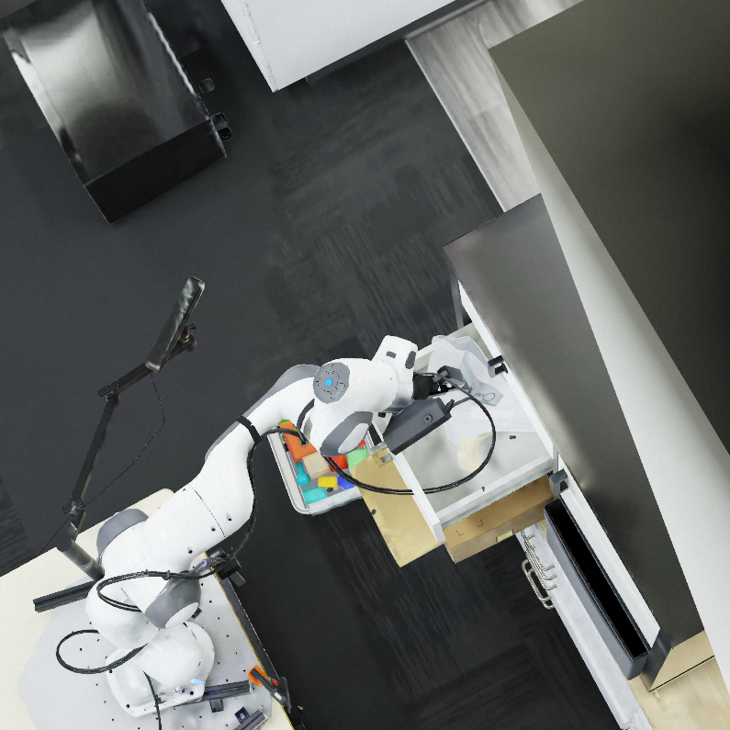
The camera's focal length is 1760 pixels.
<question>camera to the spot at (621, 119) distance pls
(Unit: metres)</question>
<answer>1.74 m.</answer>
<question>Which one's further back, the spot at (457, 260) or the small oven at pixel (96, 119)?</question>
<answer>The small oven at pixel (96, 119) is deeper.</answer>
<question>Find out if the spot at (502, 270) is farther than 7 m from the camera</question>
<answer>No.</answer>
